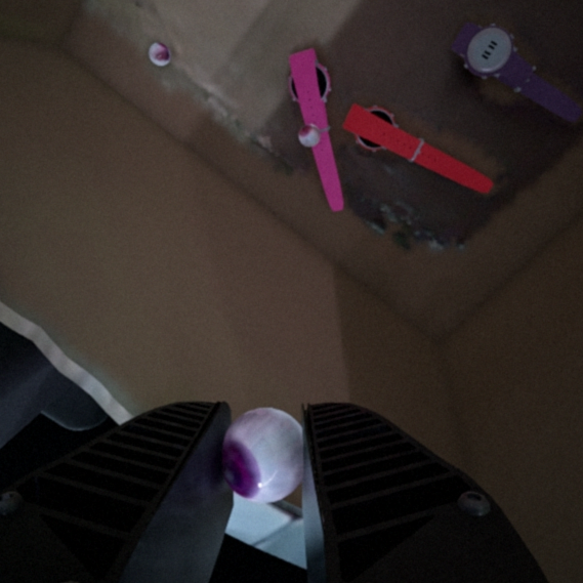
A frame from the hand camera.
Query: How far away from the viewer does the red strap @ (363,124) sit?
Result: Somewhere near 15.2 inches.
Query: Pixel (228,432) and the pink strip @ (304,65): which of them is farther from the lens?
Result: The pink strip @ (304,65) is the farther one.
Query: How far away from the viewer does the toy eye @ (258,475) sit?
Result: Close to 3.4 inches.
Query: Based on this photo, what's the distance between the red strap @ (363,124) and the toy eye @ (258,475)?
Result: Somewhere around 13.9 inches.
Query: I want the one farther from the camera, pixel (476,313) or pixel (105,514).
Result: Pixel (476,313) is further away.
Query: How far does the pink strip @ (304,65) sit from pixel (244,308)?
Result: About 8.8 inches, straight-line.
